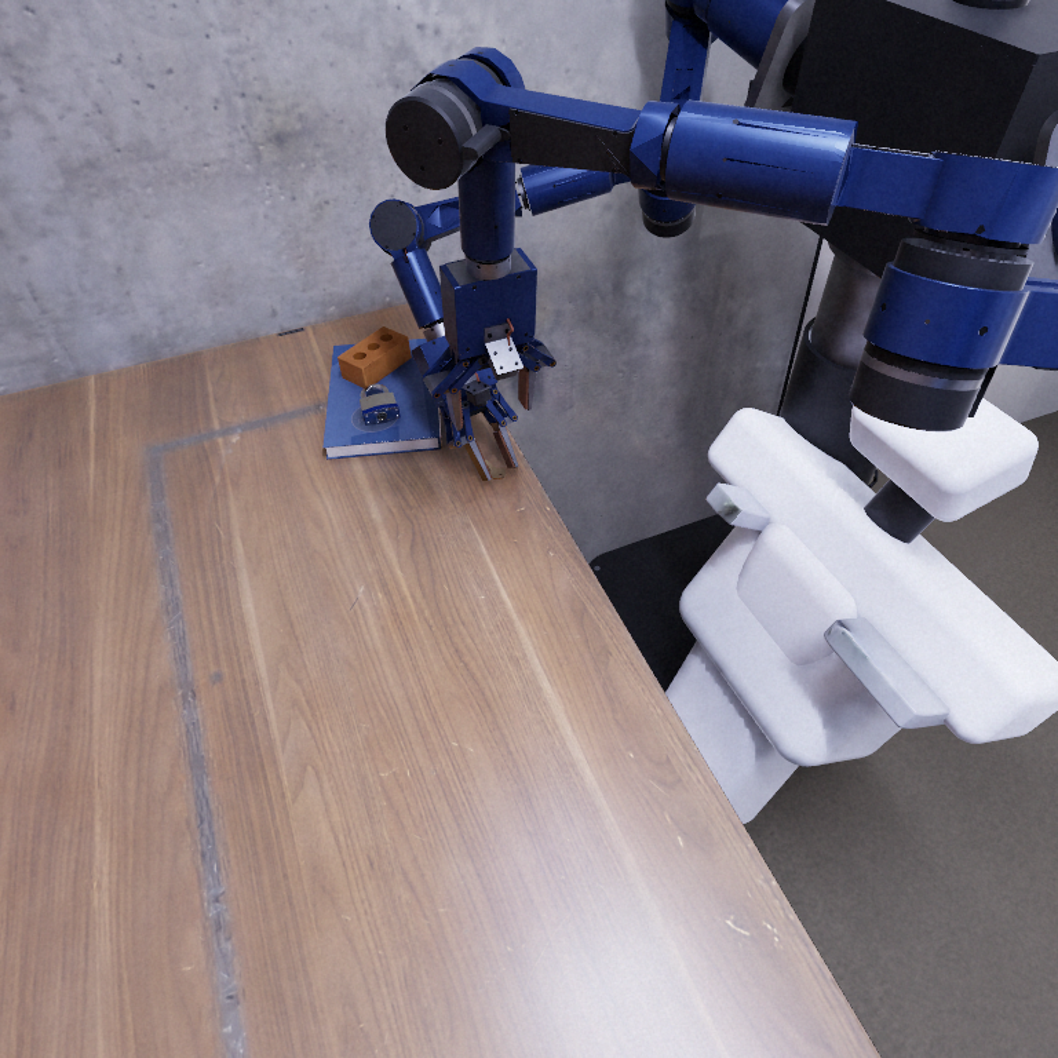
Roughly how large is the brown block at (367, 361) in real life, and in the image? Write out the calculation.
Real span ~ 11.6 cm
Edge pixels: (343, 378), (407, 336)
Span in pixels = sqrt((407 - 343)**2 + (378 - 336)**2) = 77 px
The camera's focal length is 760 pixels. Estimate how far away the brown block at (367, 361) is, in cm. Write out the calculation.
Distance from the camera = focal length * real span / span in pixels = 760 * 11.6 / 77 = 114.5 cm
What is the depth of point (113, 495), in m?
1.019
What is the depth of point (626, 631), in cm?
85.6
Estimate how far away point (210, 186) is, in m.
1.090
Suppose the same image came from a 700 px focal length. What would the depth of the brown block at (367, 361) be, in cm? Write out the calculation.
Distance from the camera = focal length * real span / span in pixels = 700 * 11.6 / 77 = 105.5 cm
